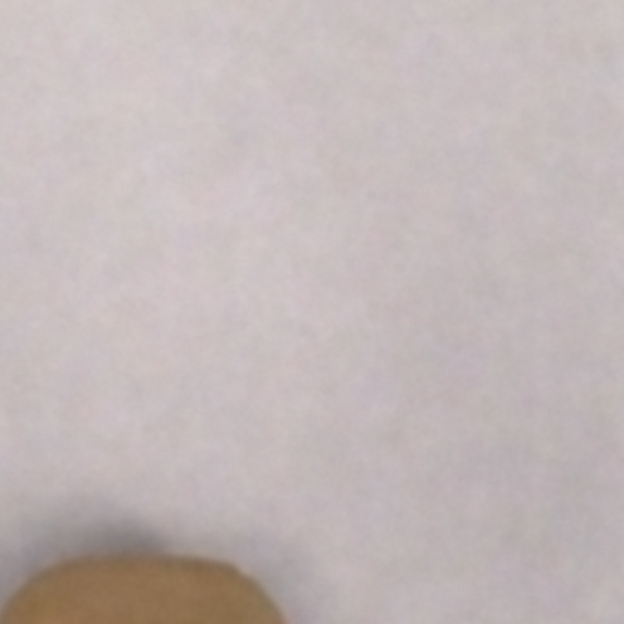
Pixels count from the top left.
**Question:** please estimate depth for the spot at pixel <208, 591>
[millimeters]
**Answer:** 137 mm

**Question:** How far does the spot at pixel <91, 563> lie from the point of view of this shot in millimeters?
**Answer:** 142 mm

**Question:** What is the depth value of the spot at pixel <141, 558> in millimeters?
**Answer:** 147 mm

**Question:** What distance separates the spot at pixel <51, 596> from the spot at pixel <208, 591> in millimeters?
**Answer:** 31 mm

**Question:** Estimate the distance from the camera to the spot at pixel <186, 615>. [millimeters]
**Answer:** 129 mm

